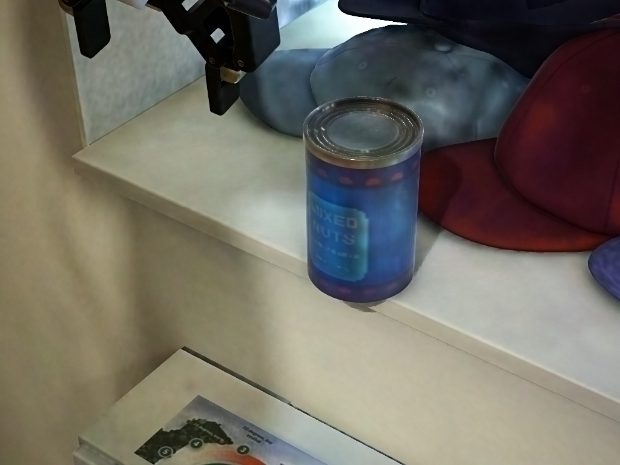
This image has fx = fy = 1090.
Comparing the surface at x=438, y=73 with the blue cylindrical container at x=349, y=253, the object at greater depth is the surface at x=438, y=73.
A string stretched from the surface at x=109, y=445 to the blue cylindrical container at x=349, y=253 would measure 28.4 centimetres.
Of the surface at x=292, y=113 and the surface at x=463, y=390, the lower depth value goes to the surface at x=463, y=390.
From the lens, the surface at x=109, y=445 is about 85.0 centimetres away.
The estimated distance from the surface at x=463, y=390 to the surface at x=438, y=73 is 25.0 centimetres.
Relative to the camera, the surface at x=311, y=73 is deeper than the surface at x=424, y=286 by 18.0 centimetres.
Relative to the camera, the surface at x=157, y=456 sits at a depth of 83.9 centimetres.
